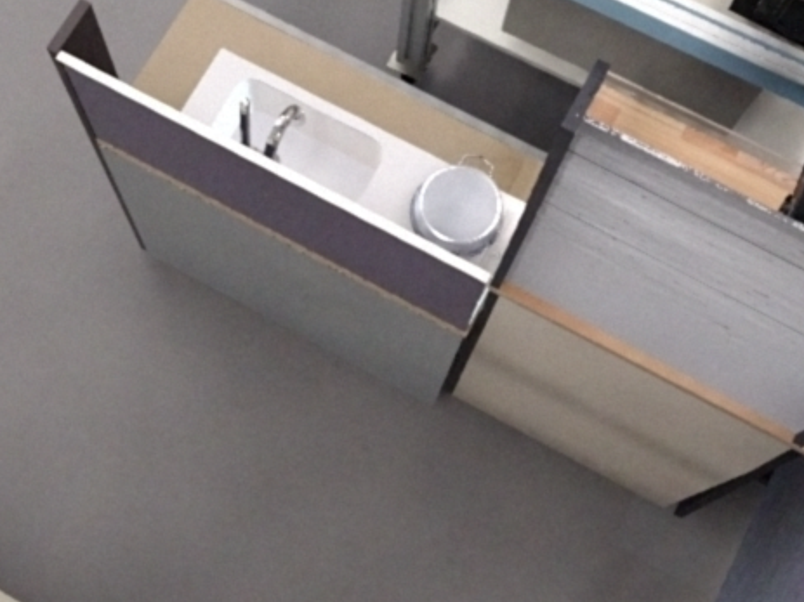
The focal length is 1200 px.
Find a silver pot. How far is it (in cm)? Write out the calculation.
Location: (452, 200)
Opposite edges: (443, 166), (470, 256)
Size in the image = sqrt((470 - 443)^2 + (256 - 166)^2) = 94 px
True size ≈ 9.8 cm
Distance from the camera = focal length * true size / size in the image = 1200 * 9.8 / 94 = 125.1 cm
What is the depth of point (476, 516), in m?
1.71
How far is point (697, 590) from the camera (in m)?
1.68
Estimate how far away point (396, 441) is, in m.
1.74
